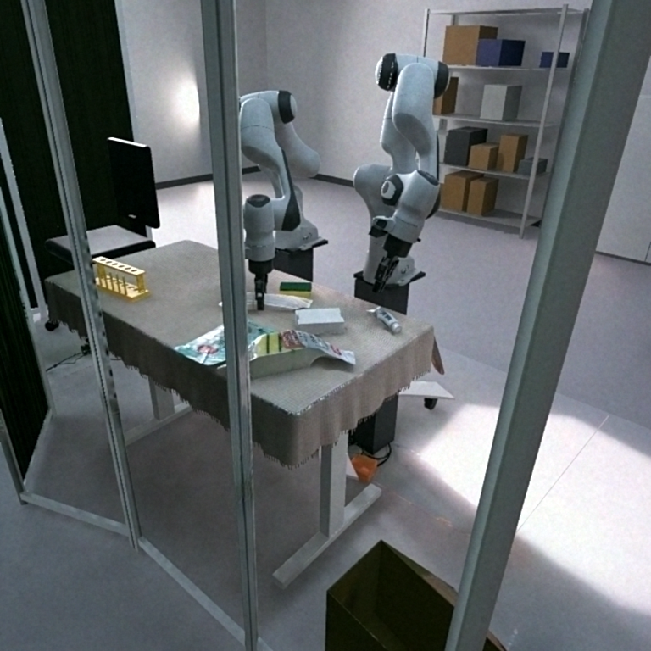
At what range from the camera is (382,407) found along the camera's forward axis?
208.9 centimetres

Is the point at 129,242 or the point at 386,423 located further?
the point at 129,242

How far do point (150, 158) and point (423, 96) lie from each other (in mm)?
1785

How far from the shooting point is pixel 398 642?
1476 mm

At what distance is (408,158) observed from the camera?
1689 millimetres

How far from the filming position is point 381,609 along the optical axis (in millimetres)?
1519

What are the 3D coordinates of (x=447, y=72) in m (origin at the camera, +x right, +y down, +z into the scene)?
(0.355, -0.739, 1.564)

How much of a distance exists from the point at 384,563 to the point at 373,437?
0.713m

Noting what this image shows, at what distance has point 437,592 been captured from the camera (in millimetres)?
1286

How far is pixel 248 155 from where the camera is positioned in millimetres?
1645

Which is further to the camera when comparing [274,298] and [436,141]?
[274,298]

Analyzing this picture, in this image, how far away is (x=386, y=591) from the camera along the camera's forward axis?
147.0cm

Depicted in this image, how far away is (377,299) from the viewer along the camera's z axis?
1871 mm

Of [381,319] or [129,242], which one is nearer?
[381,319]

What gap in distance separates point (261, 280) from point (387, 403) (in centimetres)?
79.8

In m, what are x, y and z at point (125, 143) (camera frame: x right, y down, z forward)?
(-1.064, -0.969, 2.853)

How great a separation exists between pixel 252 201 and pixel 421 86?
0.562 meters
